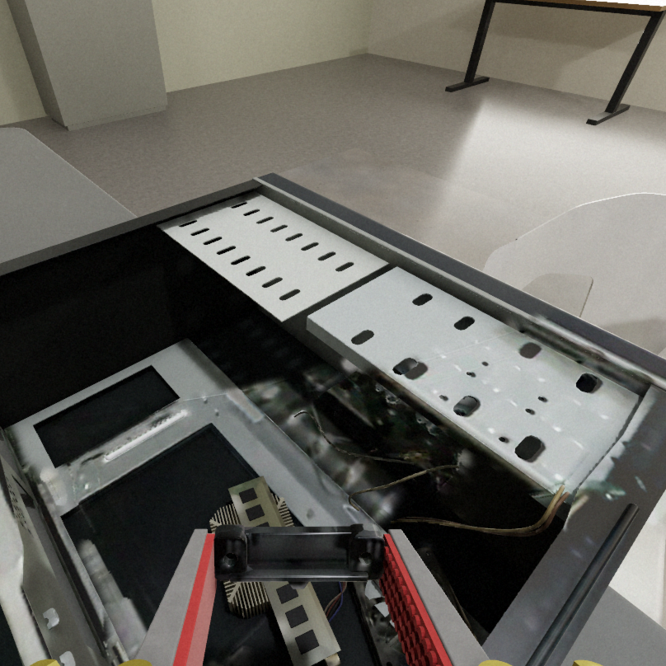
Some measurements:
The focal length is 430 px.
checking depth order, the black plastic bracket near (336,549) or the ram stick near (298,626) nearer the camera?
The black plastic bracket is in front.
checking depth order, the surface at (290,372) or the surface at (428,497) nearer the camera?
The surface at (428,497) is in front.
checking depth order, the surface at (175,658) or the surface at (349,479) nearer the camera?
The surface at (175,658) is in front.
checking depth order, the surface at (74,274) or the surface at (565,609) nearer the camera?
The surface at (565,609) is in front.
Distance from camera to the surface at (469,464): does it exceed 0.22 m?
Yes
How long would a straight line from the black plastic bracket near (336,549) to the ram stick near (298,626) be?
That's roughly 0.169 m.
